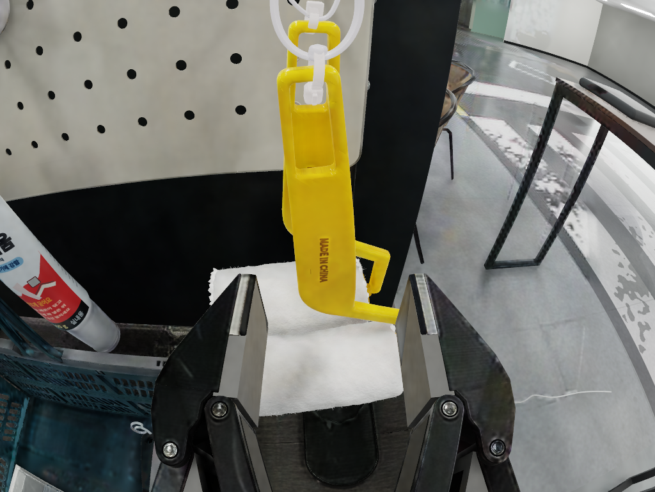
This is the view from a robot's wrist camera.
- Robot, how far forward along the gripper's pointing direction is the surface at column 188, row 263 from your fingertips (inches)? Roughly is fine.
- Estimated 6in.
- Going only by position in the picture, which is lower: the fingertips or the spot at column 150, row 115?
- In the picture, the fingertips appear lower than the spot at column 150, row 115.
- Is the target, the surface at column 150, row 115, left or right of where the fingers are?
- I'd say left.
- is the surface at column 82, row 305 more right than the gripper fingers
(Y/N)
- N
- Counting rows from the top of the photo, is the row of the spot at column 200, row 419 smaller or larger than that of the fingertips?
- The row number is larger for the spot at column 200, row 419.
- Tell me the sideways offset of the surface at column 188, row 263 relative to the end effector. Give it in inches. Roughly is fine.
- Roughly 6in to the left for the surface at column 188, row 263.
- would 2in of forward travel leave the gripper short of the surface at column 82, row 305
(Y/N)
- N
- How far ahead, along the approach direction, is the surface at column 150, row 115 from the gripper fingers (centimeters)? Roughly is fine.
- It's 10cm.
